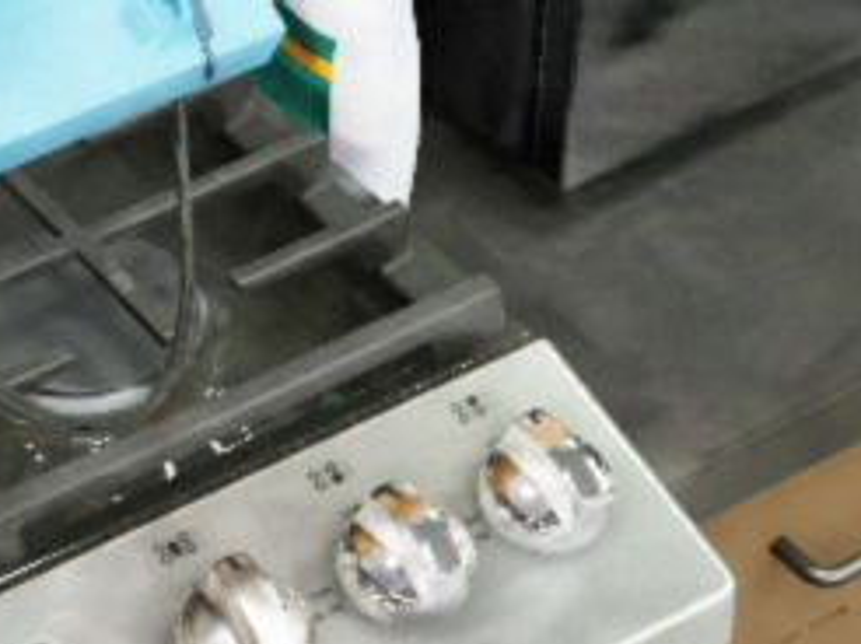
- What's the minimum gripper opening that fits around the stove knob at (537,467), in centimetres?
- The stove knob at (537,467): about 5.2 centimetres.
